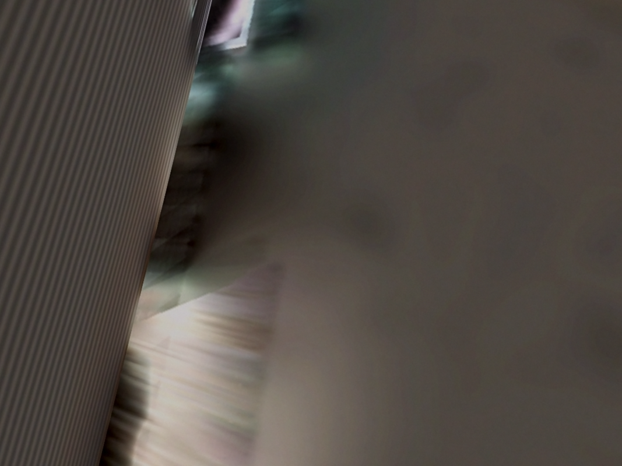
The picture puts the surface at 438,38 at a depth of 375 millimeters.
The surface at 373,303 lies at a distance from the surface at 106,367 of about 129 millimeters.
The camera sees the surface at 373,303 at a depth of 312 millimeters.
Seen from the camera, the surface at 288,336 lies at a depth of 302 millimeters.
